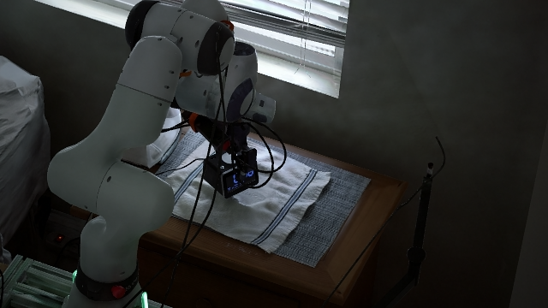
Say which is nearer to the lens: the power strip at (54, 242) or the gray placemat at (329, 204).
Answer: the gray placemat
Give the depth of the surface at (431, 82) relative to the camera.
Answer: 4.51 metres
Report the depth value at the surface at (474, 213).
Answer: 4.68 metres
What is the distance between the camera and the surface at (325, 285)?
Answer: 4.33 metres
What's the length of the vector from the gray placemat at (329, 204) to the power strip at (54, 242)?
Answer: 1.00 metres
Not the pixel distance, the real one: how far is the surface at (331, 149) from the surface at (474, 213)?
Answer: 0.37 metres
